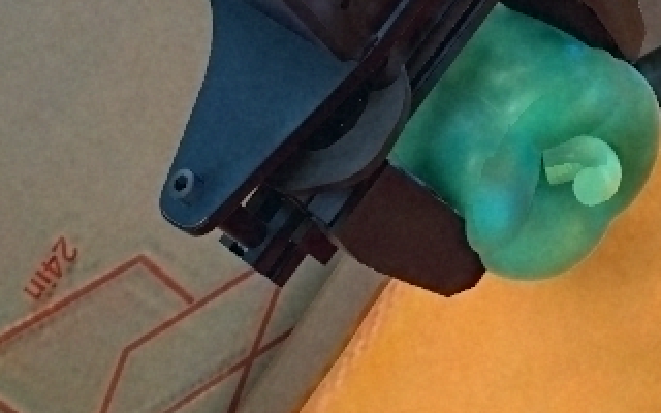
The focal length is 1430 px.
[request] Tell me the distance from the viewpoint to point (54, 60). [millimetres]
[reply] 313 mm
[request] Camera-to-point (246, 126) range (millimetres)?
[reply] 227 mm
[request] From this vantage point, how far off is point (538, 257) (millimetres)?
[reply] 264 mm
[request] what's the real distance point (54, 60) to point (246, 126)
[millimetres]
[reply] 100 mm
